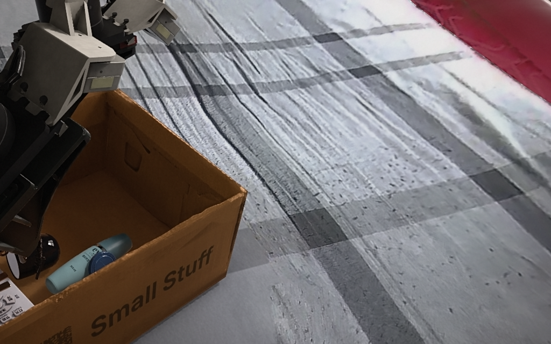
What distance separates the surface at (79, 56) from the camera? (Unit: cm)
Answer: 36.8cm.
What distance separates the surface at (99, 328) from the camera? (Unit: cm)
Answer: 45.3cm.
What distance separates the surface at (26, 244) from the camera? (Unit: cm)
Answer: 42.8cm.
What distance separates the surface at (129, 337) from the camera? (Unit: cm)
Answer: 49.9cm.
What distance separates the surface at (16, 120) from the camera? (Unit: cm)
Answer: 37.0cm.
What distance separates the surface at (32, 45) from the camera? (Unit: cm)
Answer: 38.2cm.
What's the depth to the surface at (215, 237)? (Unit: cm)
Answer: 52.0cm.
